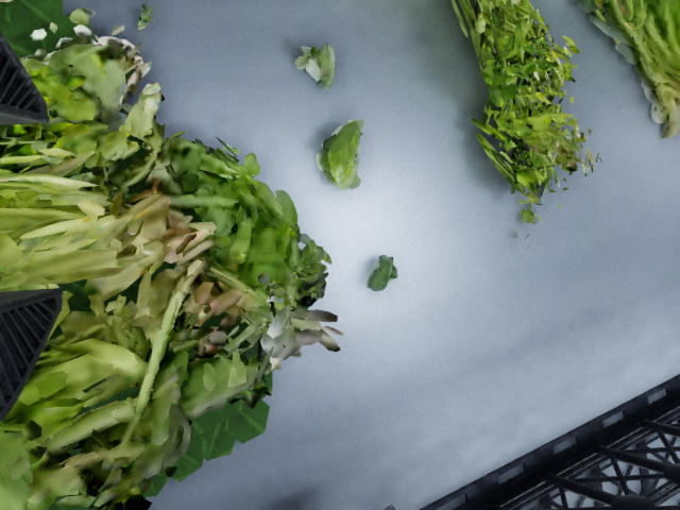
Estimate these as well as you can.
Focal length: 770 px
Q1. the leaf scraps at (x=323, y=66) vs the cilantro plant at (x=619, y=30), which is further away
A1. the cilantro plant

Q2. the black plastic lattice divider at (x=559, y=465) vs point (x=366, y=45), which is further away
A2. the black plastic lattice divider at (x=559, y=465)

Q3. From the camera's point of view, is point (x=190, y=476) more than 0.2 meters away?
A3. yes

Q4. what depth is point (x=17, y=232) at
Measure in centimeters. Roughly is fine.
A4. It's 24 centimeters away.

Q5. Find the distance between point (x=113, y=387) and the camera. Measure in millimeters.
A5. 251 millimeters or so.

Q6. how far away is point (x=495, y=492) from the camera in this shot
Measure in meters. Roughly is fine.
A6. That's 0.41 meters.

